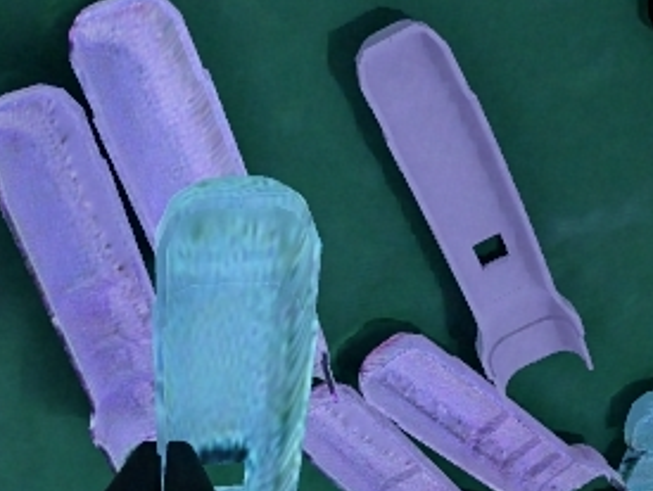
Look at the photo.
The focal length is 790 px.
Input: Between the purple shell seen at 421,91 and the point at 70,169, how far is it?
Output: 0.063 metres
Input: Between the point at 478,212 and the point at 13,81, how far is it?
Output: 0.088 metres
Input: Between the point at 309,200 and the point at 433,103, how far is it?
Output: 0.029 metres
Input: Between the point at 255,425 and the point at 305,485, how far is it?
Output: 0.091 metres
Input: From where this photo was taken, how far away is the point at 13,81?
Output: 0.124 metres
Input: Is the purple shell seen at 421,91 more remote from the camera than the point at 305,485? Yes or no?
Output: No
